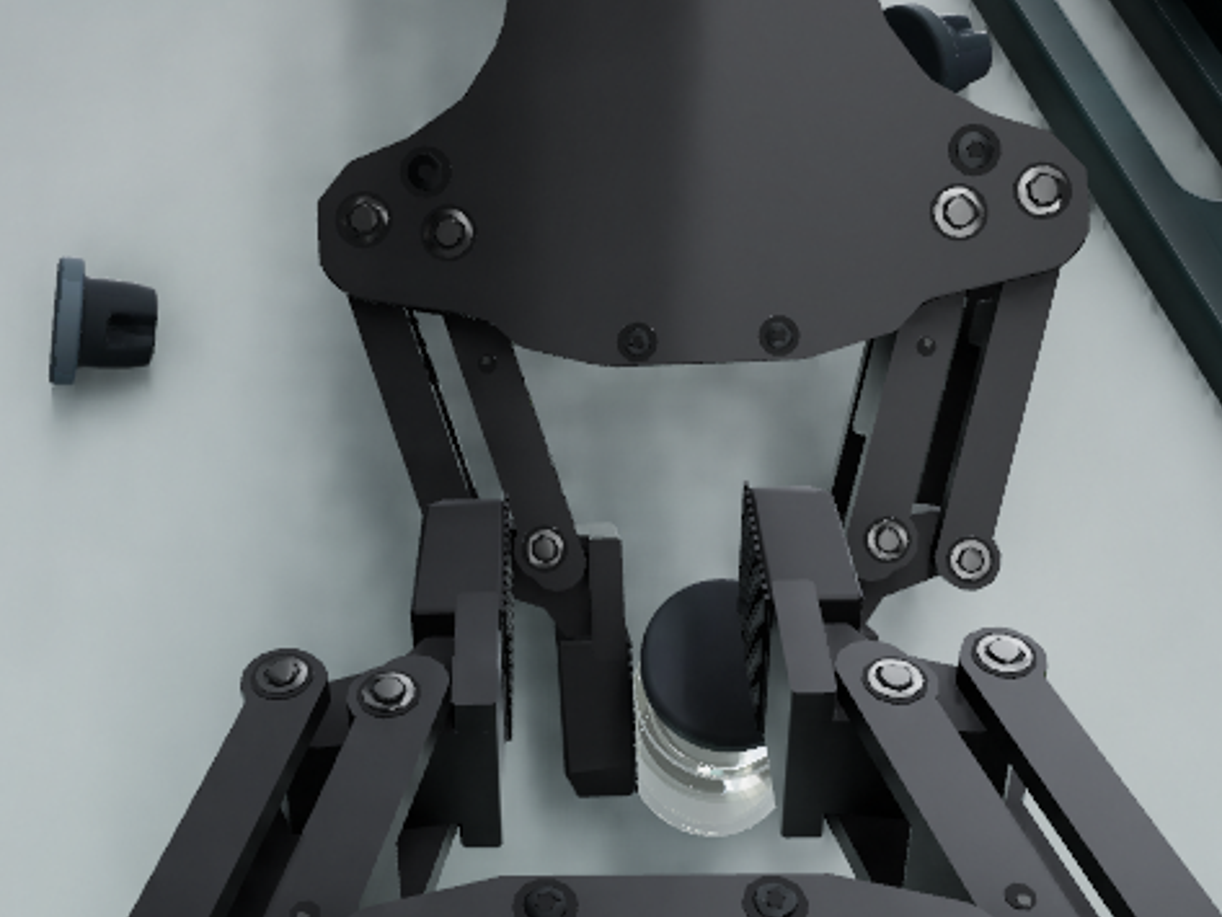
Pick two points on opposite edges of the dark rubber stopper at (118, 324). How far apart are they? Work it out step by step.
True size ≈ 1.6 cm
Opposite edges: (52, 319), (157, 327)
Apparent size = √((157 − 52)² + (327 − 319)²) = 105 px
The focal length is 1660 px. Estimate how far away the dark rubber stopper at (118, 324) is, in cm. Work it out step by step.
Depth = focal length × true size / apparent size = 1660 × 1.6 / 105 = 25.3 cm
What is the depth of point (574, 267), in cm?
19.5
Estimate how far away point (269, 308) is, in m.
0.26
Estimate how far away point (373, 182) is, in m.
0.20
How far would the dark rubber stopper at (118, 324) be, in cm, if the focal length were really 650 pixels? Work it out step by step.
Depth = focal length × true size / apparent size = 650 × 1.6 / 105 = 9.9 cm
